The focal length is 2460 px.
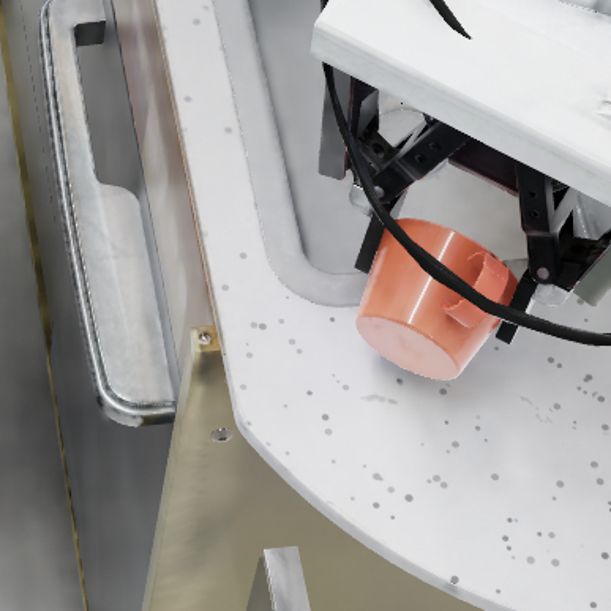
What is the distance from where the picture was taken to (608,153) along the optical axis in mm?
773

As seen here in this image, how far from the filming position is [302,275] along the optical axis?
3.248ft

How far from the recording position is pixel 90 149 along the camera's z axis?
1.169 m

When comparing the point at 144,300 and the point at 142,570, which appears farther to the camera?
the point at 142,570

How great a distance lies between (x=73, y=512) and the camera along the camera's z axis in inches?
59.94

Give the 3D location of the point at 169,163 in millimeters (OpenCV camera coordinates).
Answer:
(-58, -61, 1058)

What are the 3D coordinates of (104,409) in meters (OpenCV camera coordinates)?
(-0.090, 0.047, 1.108)

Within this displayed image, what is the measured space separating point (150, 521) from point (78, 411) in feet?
0.844

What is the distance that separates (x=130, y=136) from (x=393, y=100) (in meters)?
0.129

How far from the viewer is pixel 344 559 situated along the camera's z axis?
117.1 cm

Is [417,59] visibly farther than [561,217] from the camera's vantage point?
No

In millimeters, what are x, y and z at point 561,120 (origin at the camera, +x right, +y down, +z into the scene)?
(81, -58, 777)

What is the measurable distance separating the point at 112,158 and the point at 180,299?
0.621ft

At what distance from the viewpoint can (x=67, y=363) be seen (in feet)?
4.876

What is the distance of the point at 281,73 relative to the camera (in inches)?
44.60

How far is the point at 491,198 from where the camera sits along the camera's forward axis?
3.647 ft

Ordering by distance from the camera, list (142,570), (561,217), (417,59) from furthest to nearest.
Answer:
(142,570), (561,217), (417,59)

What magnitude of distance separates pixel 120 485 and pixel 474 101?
0.566 metres

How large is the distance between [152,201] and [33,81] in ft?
1.568

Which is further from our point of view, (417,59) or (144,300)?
(144,300)

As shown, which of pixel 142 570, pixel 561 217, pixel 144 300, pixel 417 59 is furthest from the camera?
pixel 142 570

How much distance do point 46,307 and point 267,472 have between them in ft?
1.795

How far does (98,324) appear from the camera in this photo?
44.01 inches
